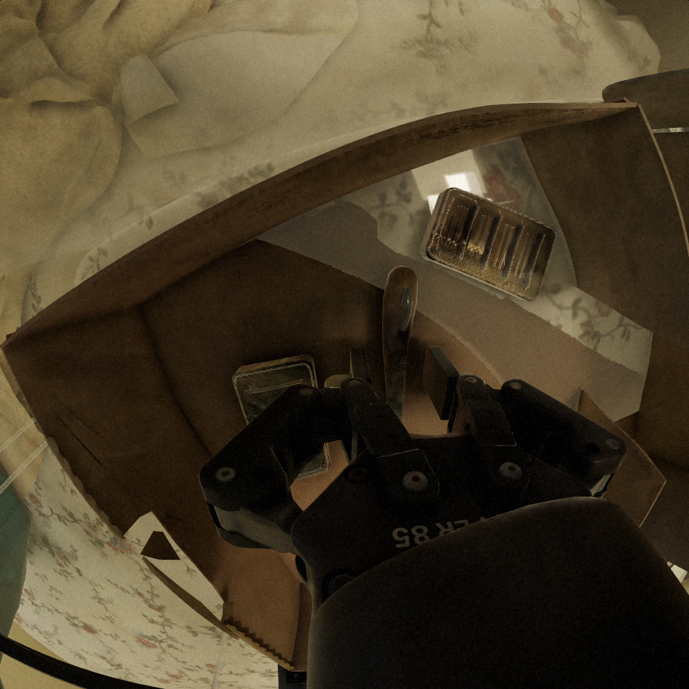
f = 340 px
Operator: Compute the depth of the slender brown tapered rod at pixel (395, 344) in camera coordinates. I need it in centimetres.
Robot: 16.3 cm
Operator: Compute the depth of point (655, 420) in camera coordinates. I need it in centimetres.
Robot: 19.7 cm
Operator: Compute the depth of point (642, 488) in camera coordinates. I need it in centimetres.
Robot: 13.3 cm
Operator: Compute the depth of point (242, 333) in camera coordinates. I need it in centimetres.
Robot: 18.1 cm
Operator: Compute the depth of point (504, 511) in camera coordinates. I need it in centimetres.
Robot: 6.9 cm
